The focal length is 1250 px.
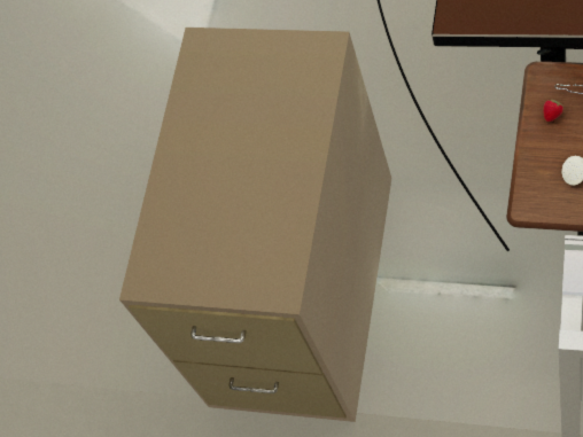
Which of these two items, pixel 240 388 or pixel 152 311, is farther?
pixel 240 388

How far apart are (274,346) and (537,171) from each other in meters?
0.675

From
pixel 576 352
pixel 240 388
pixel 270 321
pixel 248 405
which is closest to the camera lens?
pixel 576 352

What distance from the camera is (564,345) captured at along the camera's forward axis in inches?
93.33

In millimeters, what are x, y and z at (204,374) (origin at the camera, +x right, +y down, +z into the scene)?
(-205, 370, 2968)

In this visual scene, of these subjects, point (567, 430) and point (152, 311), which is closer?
point (152, 311)

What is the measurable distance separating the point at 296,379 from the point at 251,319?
364 mm

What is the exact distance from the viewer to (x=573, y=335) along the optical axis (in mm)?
2376

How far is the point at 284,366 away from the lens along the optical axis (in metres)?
2.814

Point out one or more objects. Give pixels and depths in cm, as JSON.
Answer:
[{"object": "white skimmer", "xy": [575, 181], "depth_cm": 251.2}]

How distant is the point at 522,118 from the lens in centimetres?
261.9

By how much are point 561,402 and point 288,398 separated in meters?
0.700

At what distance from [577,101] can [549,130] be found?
90 millimetres

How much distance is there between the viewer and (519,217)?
2.519 m

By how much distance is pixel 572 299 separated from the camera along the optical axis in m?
2.450

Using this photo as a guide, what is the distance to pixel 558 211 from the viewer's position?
2.507 metres

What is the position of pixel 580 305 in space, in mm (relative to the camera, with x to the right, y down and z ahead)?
(567, 171, 2442)

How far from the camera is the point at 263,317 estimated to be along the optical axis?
2.558m
